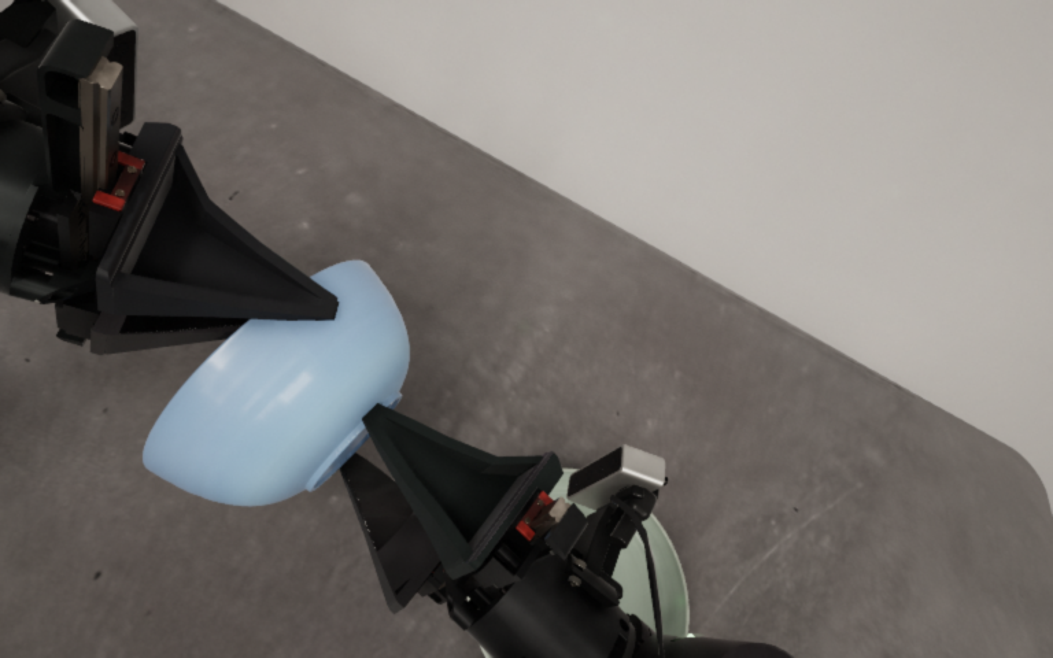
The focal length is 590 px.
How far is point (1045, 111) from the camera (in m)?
0.55
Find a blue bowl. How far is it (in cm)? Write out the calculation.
Pixel: (259, 385)
Opposite edges: (193, 493), (390, 296)
Span in the image = √((390 - 193)² + (493 - 296)²) = 279 px
True span ≈ 11.7 cm
Distance = focal length × true span / span in the image = 590 × 11.7 / 279 = 24.7 cm
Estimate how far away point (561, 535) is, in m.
0.22
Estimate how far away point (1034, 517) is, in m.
0.78
